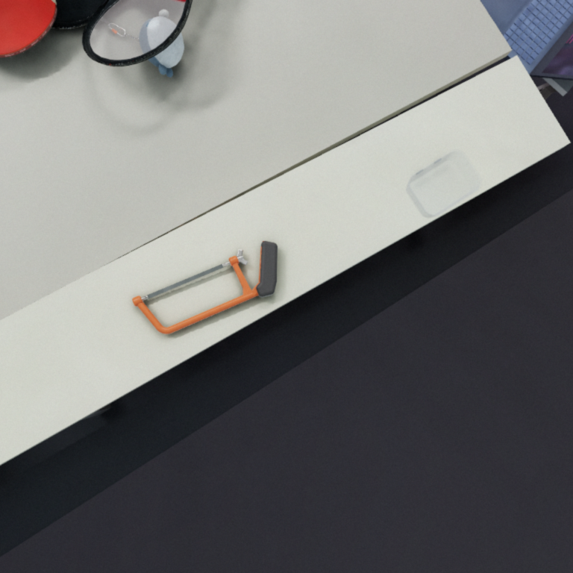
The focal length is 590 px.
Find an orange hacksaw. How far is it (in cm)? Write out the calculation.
Location: (265, 272)
Edges: (144, 314), (277, 263)
Apparent span = √((277 − 144)² + (314 − 263)²) = 142 px
Real span ≈ 23.0 cm
Depth = focal length × real span ÷ apparent span = 590 × 23.0 ÷ 142 = 95.6 cm
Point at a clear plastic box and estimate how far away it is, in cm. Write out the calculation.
Location: (433, 184)
Edges: (413, 203), (472, 164)
Apparent span = √((472 − 413)² + (203 − 164)²) = 71 px
Real span ≈ 12.8 cm
Depth = focal length × real span ÷ apparent span = 590 × 12.8 ÷ 71 = 106.4 cm
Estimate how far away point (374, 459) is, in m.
1.743
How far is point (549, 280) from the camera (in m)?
1.933
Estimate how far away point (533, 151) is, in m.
1.138
